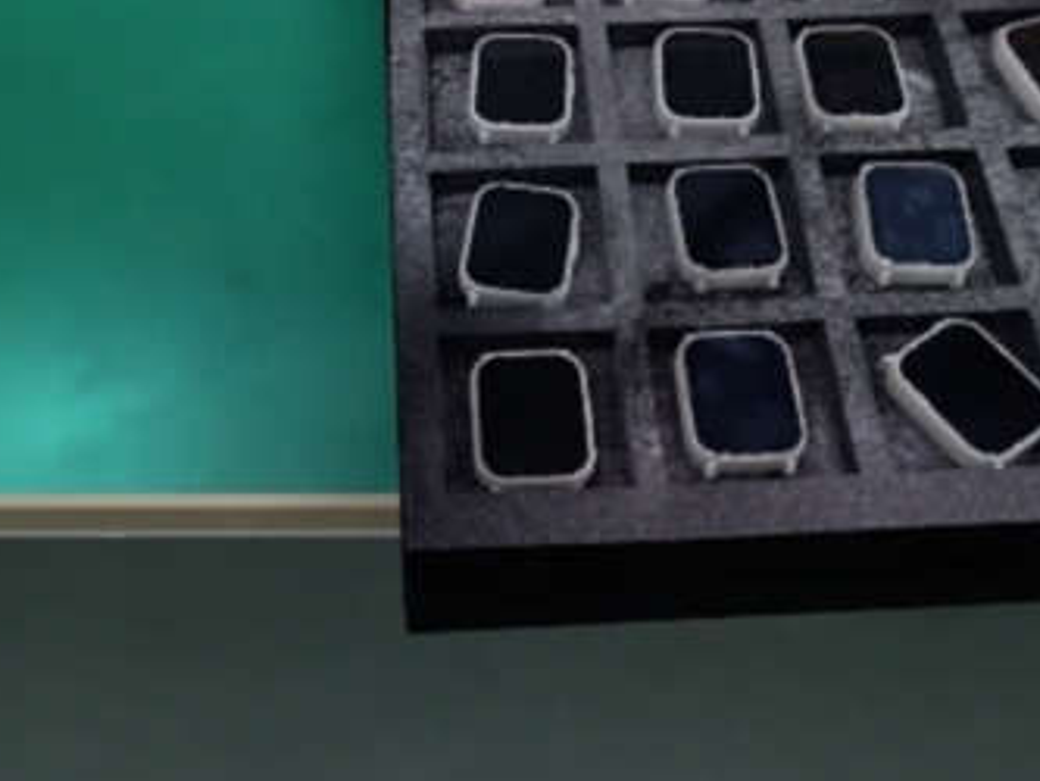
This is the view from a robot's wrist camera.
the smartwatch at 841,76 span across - 1.5 in
